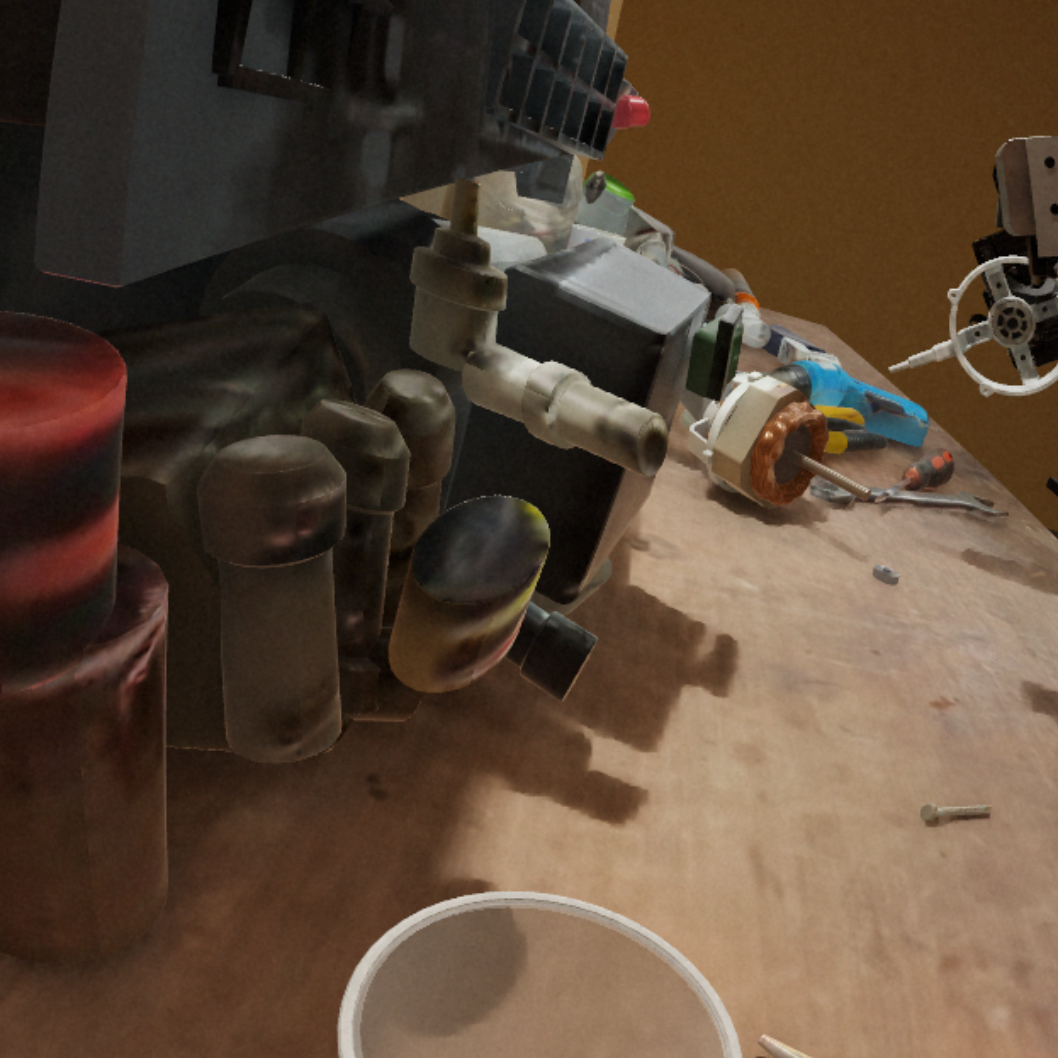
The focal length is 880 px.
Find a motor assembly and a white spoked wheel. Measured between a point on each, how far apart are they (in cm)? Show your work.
Motor assembly: pixel (765, 442), depth ≈ 51.9 cm
White spoked wheel: pixel (1006, 326), depth ≈ 48.1 cm
Offset in the image plane ≈ 17.8 cm
Depth offset = 51.9 − 48.1 = 3.8 cm
Straight-line distance = √(offset in the image plane² + depth offset²) = √(17.8² + 3.8²) = 18.2 cm
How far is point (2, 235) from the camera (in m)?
0.24
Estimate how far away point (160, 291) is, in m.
0.35
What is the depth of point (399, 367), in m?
0.28
